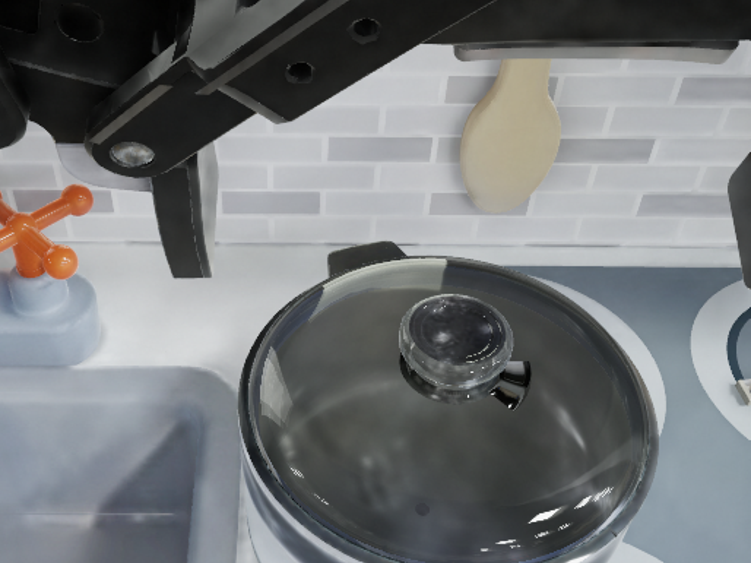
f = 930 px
- lateral move to align with the pot lid @ [462, 380]: 0.5 in right
- lateral move to align with the wooden spoon: 2.5 in right
- the orange cross-shaped tap handle @ [35, 263] left-right relation to gripper: left
- required lateral move for point [517, 92]: right
- end effector to the orange cross-shaped tap handle @ [35, 263] axial: 6.1 in
- the wooden spoon approach depth from the jaw tips: 6.4 in
